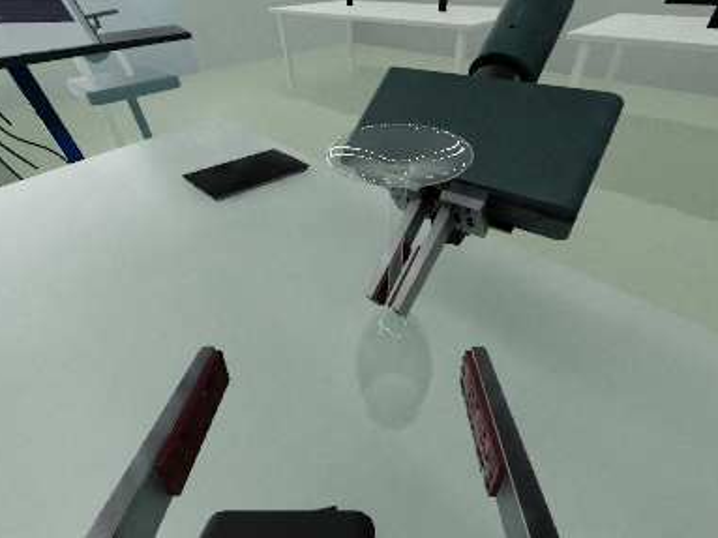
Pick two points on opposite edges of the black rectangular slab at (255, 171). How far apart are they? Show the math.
Real span ≈ 20.2 cm
Opposite edges: (197, 189), (299, 159)
Span in pixels = √((299 - 197)² + (189 - 159)²) = 106 px
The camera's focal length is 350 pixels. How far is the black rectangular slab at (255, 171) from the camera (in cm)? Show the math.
Depth = focal length · real span / span in pixels = 350 · 20.2 / 106 = 66.7 cm
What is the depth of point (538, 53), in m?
0.229
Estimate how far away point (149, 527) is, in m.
0.089
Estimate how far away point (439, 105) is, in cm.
22.4
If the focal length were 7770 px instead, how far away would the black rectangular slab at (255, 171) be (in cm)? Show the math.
Depth = focal length · real span / span in pixels = 7770 · 20.2 / 106 = 1480.7 cm
